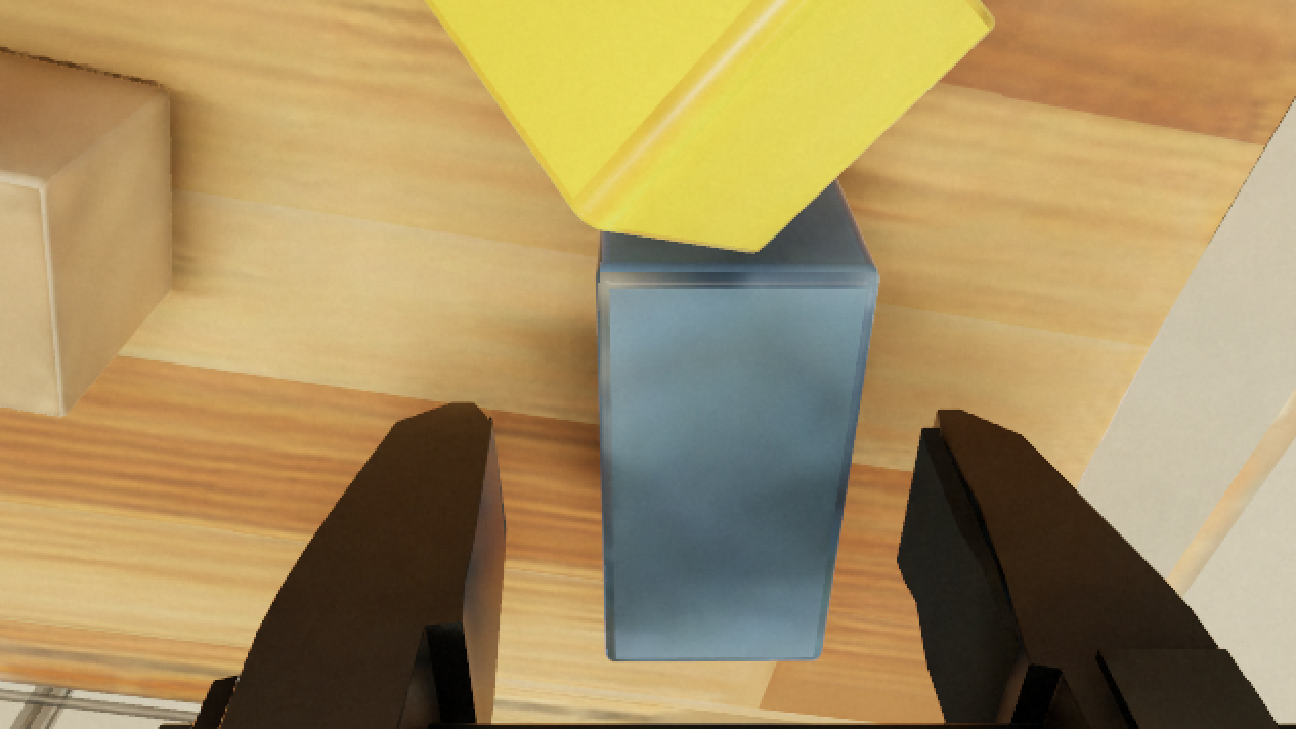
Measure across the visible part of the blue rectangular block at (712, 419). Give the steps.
Real size ≈ 2.8 cm
Edge pixels: (600, 419), (857, 419)
Apparent size = 857 − 600 = 257 px
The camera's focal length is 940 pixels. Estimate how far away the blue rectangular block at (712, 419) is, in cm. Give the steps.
Distance from the camera = focal length × real size / apparent size = 940 × 2.8 / 257 = 10.2 cm
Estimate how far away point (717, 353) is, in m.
0.098
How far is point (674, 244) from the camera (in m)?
0.098
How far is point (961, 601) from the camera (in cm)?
9.5
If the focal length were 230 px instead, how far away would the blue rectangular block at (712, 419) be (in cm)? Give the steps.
Distance from the camera = focal length × real size / apparent size = 230 × 2.8 / 257 = 2.5 cm
